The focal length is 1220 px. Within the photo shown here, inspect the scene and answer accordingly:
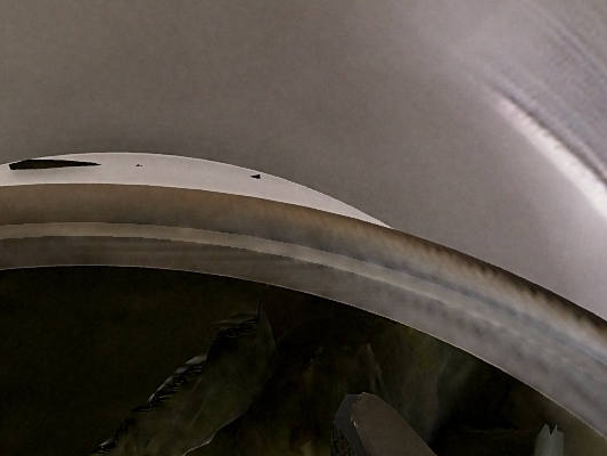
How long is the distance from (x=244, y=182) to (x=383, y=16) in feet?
0.212

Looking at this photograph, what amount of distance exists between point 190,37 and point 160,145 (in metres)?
0.024

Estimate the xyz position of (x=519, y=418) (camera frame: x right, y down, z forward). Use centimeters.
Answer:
(4.6, 4.1, 27.2)

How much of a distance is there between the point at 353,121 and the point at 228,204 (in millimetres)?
137

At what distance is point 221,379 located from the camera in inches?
8.03

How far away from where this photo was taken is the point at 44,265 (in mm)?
146

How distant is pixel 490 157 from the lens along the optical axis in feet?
0.893

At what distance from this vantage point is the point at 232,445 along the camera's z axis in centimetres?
23.3

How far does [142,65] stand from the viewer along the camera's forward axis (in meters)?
0.259

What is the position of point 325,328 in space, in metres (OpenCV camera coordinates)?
(0.004, 0.018, 0.221)

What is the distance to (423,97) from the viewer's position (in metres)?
0.267

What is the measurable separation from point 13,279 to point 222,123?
80 millimetres

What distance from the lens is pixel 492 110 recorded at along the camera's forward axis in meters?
0.270

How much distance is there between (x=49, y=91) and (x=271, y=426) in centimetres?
8.9

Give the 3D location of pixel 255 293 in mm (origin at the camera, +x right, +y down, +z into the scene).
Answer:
(-7, 10, 189)

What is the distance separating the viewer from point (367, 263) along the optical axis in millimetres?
137

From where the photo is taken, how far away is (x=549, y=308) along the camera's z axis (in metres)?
0.139
